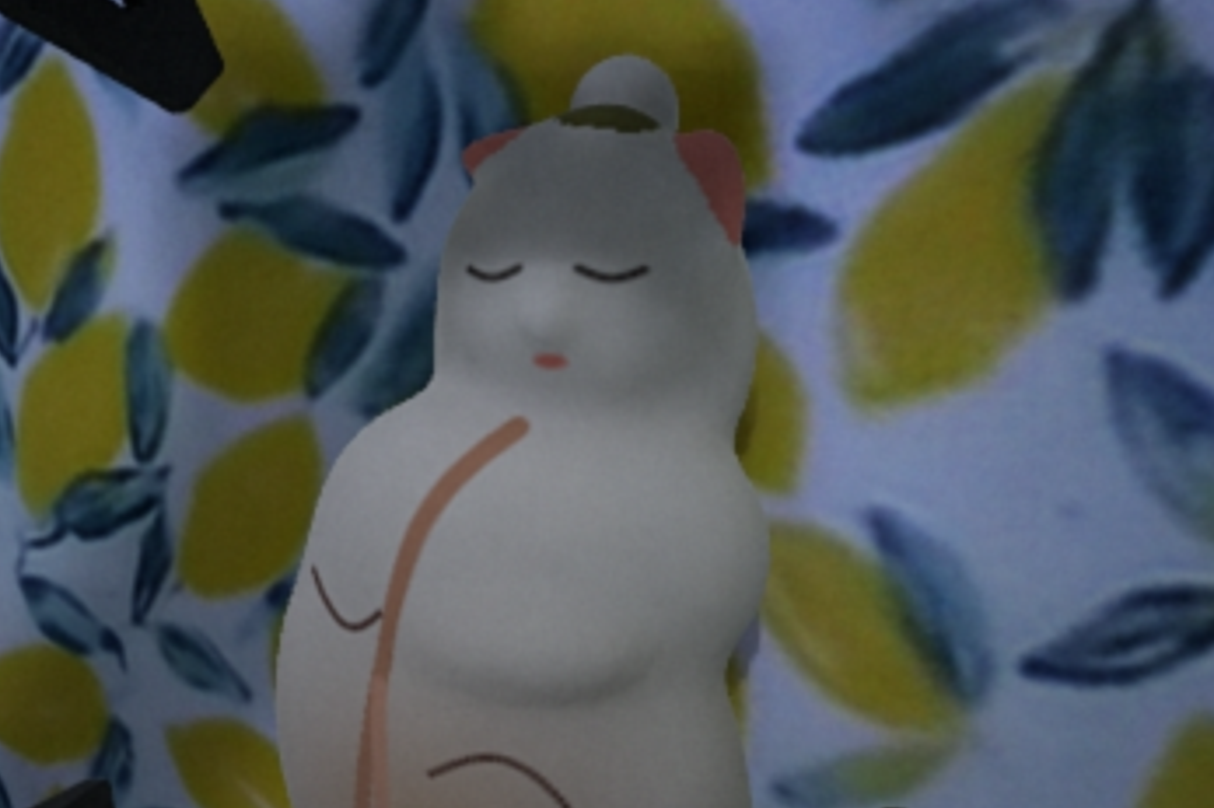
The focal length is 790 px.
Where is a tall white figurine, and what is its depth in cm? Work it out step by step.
Position in the image: (432, 736)
Opposite edges: (294, 593), (758, 604)
Span in the image = sqrt((758 - 294)^2 + (604 - 593)^2) = 464 px
Real span ≈ 8.2 cm
Distance = focal length * real span / span in the image = 790 * 8.2 / 464 = 14.0 cm
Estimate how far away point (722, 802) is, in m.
0.13
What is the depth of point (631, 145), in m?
0.12
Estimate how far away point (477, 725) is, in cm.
12.7
